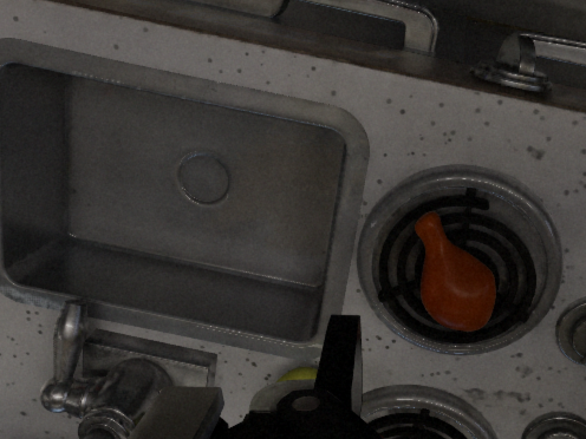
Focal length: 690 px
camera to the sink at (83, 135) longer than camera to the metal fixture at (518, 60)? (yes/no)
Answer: Yes
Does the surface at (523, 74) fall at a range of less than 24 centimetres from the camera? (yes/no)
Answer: No
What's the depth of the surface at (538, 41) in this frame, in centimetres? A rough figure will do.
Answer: Around 50 centimetres
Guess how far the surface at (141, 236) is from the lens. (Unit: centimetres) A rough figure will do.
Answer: Around 57 centimetres
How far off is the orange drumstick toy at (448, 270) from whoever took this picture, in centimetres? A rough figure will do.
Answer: Around 40 centimetres
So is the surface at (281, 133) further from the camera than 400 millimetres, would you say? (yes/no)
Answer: Yes
